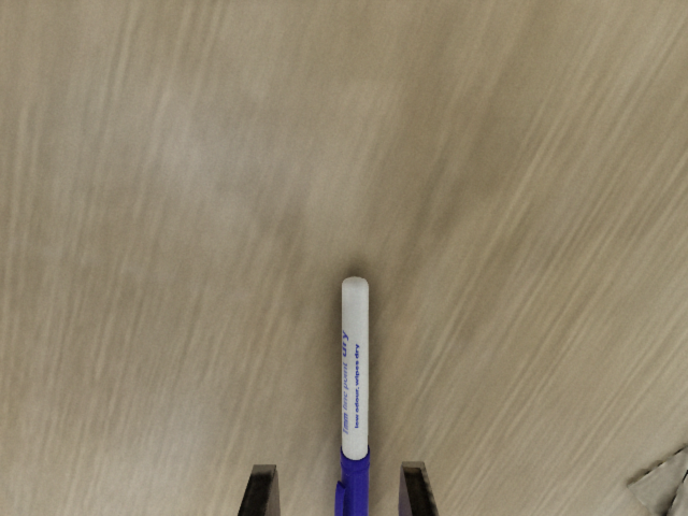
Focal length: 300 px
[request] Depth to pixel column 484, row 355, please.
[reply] About 12.5 cm.
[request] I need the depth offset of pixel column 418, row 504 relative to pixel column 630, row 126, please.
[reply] About -2.8 cm.
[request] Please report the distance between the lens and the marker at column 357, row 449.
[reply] About 12.2 cm.
